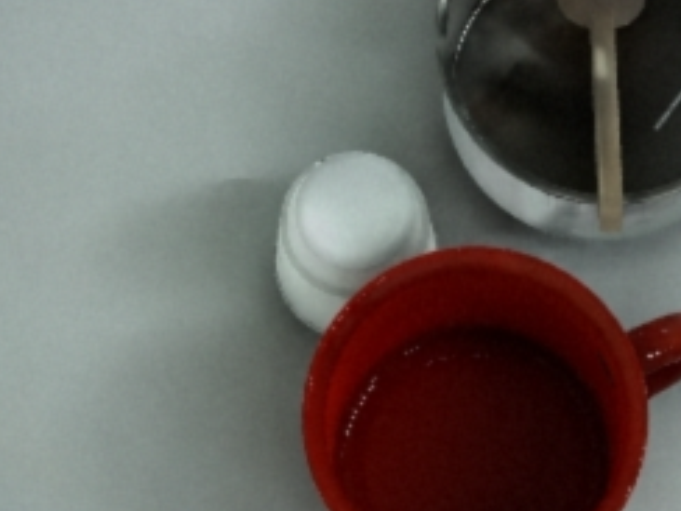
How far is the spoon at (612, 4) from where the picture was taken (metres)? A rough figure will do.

1.3 m

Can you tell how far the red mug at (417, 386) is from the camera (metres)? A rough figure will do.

1.3 m

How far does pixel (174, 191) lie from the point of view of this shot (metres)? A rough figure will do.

1.3 m

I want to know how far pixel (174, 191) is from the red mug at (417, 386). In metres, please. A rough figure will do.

0.1 m

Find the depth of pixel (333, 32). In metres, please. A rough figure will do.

1.3 m

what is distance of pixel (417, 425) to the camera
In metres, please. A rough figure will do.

1.3 m

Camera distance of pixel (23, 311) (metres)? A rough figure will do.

1.3 m

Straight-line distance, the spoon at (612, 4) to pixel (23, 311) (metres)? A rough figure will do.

0.2 m

